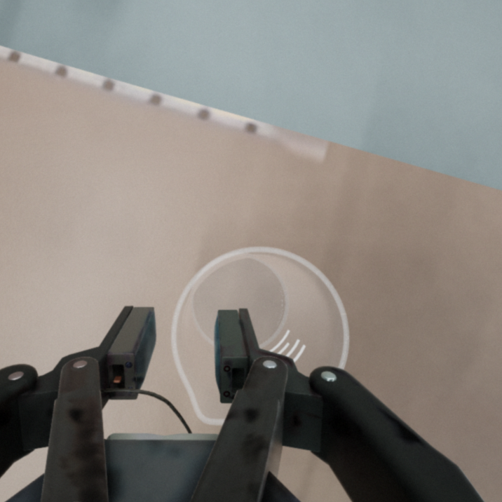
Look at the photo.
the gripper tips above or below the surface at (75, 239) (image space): below
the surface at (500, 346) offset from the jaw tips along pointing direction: 3 inches
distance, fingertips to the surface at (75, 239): 5 inches
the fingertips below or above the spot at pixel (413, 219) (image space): below
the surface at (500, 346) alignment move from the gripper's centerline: 9 inches to the right, then 2 inches down
